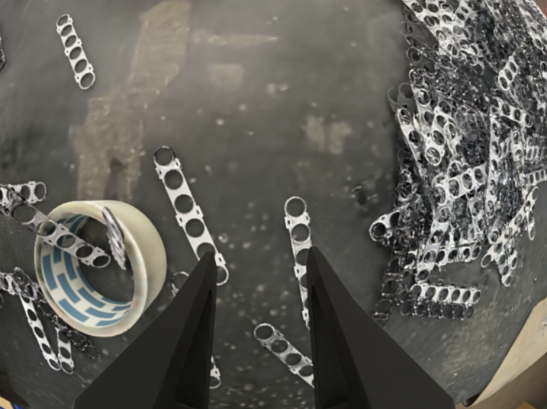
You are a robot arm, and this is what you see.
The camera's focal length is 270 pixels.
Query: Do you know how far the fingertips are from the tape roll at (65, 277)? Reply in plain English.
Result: 16.8 centimeters from the fingertips.
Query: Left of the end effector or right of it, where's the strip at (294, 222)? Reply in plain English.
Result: Going by the photo, right.
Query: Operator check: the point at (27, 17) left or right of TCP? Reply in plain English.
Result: From what I can see, left.
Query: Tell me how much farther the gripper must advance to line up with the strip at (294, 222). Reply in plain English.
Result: 7.6 centimeters or so.
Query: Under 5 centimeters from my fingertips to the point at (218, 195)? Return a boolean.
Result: False
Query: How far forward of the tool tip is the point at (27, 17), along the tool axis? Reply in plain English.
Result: 21.1 centimeters along the approach axis.
